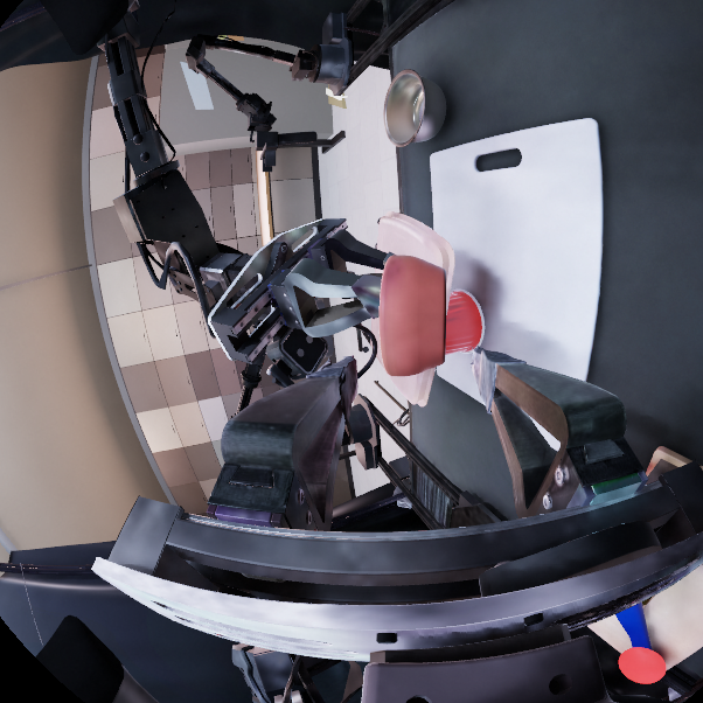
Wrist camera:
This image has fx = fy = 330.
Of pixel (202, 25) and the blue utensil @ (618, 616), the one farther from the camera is pixel (202, 25).
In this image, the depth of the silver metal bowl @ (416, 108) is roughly 42.0 cm.
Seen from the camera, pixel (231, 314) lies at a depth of 20.2 cm.
